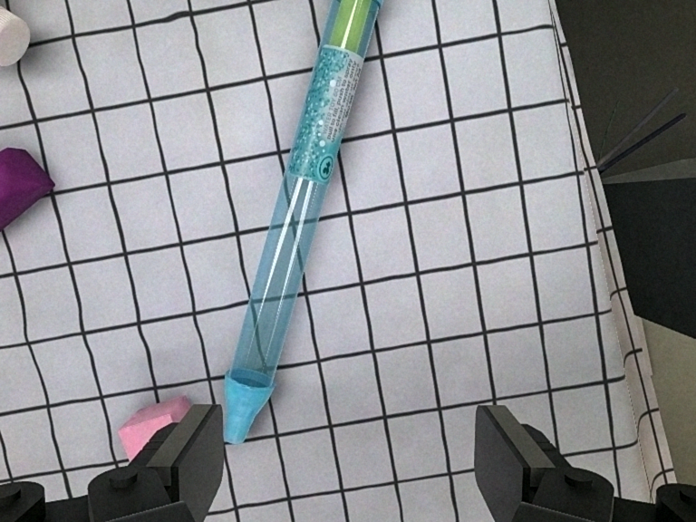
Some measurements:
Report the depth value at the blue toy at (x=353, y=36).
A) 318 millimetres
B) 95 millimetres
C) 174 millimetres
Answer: A
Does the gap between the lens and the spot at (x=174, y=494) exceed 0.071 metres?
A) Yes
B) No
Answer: A
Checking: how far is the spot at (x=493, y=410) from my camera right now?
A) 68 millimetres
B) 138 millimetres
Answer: B
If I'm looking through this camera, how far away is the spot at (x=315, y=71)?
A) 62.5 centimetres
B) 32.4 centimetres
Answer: B
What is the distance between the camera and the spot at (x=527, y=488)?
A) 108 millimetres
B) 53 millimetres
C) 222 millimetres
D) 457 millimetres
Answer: A
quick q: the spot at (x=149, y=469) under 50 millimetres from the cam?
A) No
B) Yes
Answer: A
